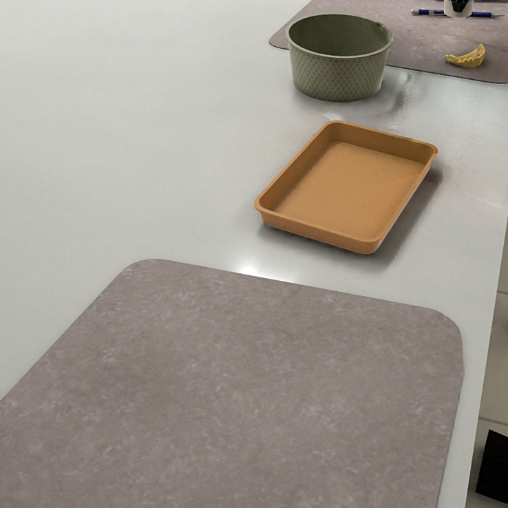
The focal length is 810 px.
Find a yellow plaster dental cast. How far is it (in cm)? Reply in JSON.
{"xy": [466, 62], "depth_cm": 123.0}
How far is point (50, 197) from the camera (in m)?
0.918
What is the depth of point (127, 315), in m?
0.773
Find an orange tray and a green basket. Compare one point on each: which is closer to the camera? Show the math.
Orange tray: at (330, 191), depth ≈ 95.5 cm
Green basket: at (350, 71), depth ≈ 109.9 cm
Compare the depths: 95.5 < 109.9
Closer to the camera: orange tray
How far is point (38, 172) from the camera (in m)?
0.957
